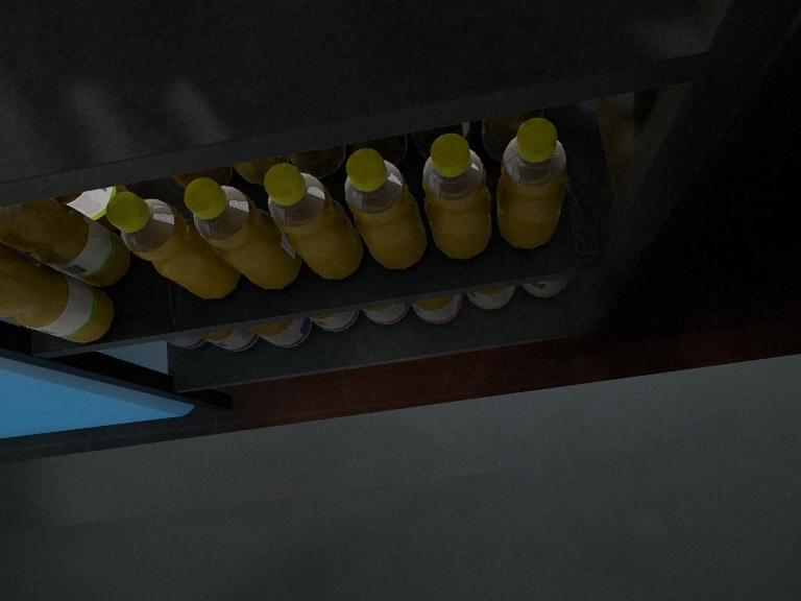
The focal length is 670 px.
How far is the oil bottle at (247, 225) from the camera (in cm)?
63.6
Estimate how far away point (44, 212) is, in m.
0.61
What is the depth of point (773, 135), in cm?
46.0
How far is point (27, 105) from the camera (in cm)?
38.8
